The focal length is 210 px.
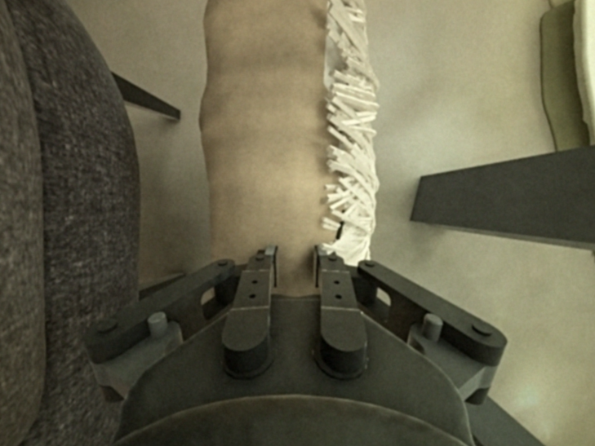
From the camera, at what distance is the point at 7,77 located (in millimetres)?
103

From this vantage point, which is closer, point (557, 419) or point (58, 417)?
point (58, 417)

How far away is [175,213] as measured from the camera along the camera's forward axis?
0.542 metres

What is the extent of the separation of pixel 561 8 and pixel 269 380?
3.952ft

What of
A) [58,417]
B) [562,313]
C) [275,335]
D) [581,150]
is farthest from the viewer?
[562,313]

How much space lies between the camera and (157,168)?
52.6 centimetres

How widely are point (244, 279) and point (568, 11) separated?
1.191 metres

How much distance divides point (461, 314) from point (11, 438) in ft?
0.782

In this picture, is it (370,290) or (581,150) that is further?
(581,150)

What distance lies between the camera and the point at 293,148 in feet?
0.397

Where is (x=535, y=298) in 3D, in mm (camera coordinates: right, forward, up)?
(842, 737, -268)

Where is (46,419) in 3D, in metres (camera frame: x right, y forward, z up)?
(-0.177, 0.147, -0.138)

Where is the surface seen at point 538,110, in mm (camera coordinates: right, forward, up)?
(778, 667, 366)

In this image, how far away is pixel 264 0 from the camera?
12.4 cm

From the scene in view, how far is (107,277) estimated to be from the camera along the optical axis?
19.1 cm

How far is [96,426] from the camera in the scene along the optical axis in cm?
18.9

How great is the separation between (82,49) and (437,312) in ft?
1.035

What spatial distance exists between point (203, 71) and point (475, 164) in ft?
2.736

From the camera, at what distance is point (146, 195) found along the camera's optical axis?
529 mm

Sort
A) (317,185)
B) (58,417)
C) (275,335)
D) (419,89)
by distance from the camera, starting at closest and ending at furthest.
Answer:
(275,335) → (317,185) → (58,417) → (419,89)

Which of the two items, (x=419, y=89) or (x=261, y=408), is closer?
(x=261, y=408)

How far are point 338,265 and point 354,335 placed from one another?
2.05 inches

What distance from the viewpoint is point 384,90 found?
0.590 metres
